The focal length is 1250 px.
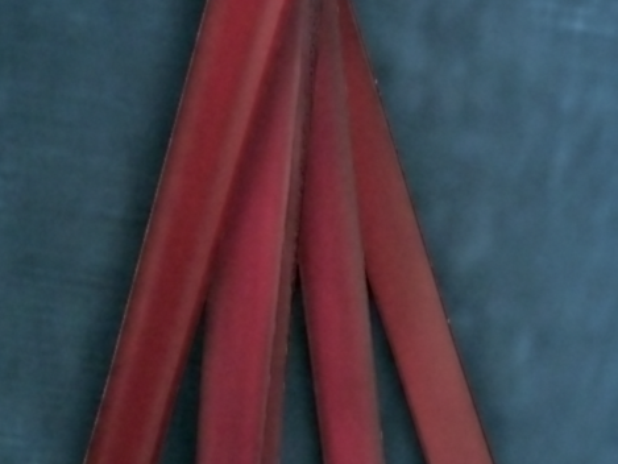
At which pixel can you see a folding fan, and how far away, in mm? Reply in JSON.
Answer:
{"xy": [297, 119], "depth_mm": 173}

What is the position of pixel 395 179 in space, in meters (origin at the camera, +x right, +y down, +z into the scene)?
(0.014, -0.008, 0.196)

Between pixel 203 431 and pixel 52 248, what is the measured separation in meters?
0.042

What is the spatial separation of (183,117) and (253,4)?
18mm

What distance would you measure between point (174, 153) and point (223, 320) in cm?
2.5

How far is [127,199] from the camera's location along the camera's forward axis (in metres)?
0.200

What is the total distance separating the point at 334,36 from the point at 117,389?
6.2cm

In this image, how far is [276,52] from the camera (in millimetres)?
167

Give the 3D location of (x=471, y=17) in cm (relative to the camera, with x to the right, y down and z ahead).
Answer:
(2.5, -3.3, 19.5)

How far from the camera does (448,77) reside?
197 mm

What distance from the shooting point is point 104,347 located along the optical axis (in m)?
0.204

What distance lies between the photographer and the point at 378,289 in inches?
7.84

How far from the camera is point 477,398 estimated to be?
0.207 m

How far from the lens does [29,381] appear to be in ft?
0.674

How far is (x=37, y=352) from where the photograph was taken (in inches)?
8.05
